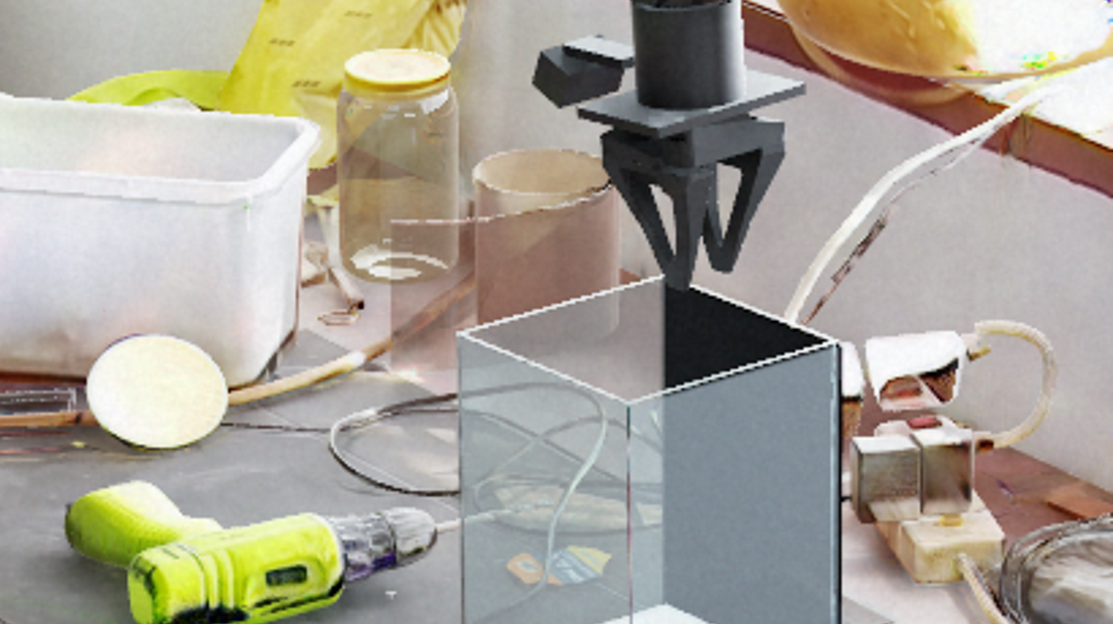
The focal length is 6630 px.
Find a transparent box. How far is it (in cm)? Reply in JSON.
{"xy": [595, 511], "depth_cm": 351.9}
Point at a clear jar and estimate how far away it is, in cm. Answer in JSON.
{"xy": [394, 137], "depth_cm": 421.1}
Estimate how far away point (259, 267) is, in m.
4.029
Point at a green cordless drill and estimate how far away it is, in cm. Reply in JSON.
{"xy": [272, 568], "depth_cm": 371.1}
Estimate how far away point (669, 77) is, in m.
3.437
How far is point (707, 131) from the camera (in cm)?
343.6
